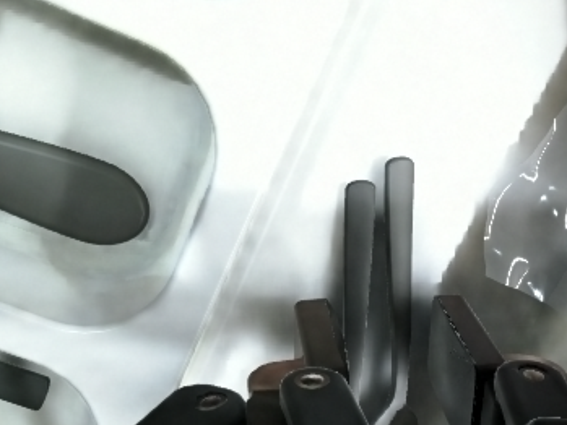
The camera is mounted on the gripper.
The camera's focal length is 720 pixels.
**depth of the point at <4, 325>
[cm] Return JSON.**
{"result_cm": 13.7}

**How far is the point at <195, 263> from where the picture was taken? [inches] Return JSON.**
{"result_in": 5.4}

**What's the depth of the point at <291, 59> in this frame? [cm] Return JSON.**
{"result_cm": 12.7}

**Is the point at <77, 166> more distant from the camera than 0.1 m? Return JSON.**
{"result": true}

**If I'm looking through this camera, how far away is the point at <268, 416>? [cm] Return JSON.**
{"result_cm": 12.4}

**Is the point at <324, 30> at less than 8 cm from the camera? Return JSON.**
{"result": false}

